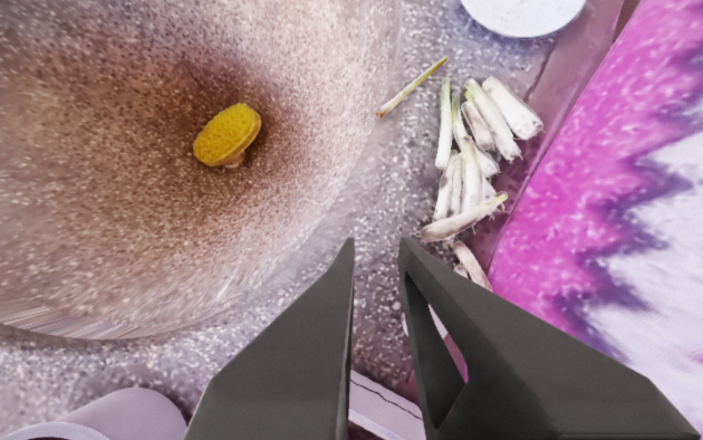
Can you see whether the point at (451,331) or the thick stalk @ (514,117) is farther from the camera? Tell me briefly.

I think the thick stalk @ (514,117).

Could you estimate how far the point at (389,44) is from the camera? Tell me briefly.

Roughly 0.233 metres from the viewpoint.

So how far away from us is the straight white stalk @ (444,158) in this picture? Tell me briefly.

Roughly 0.186 metres.

dist the point at (316,409) to the straight white stalk @ (444,158)? Tell me briefly.

~0.186 metres

The point at (389,44) from the point at (0,260), distance? Tell me briefly.

Best guess: 0.418 metres.

Looking at this photo, is the point at (643,42) farther from the camera than the yellow scrub brush @ (232,120)? True or false?

False

